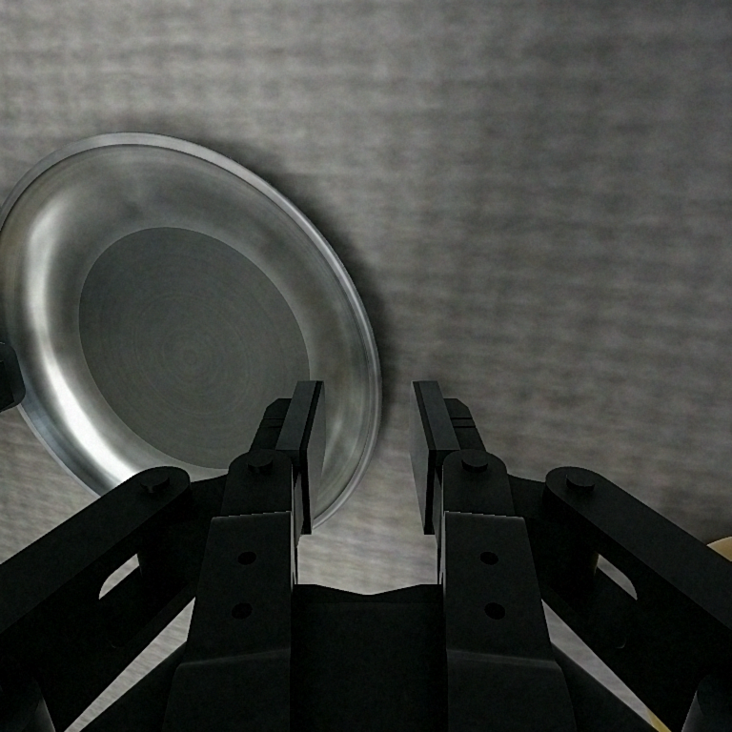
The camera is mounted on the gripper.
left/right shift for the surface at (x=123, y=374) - Left by 8.6 cm
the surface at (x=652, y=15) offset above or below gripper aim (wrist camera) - Up by 9.4 cm
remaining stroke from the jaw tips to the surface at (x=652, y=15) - 1.0 cm
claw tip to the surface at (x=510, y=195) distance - 6.9 cm
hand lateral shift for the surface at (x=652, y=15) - Right by 6.1 cm
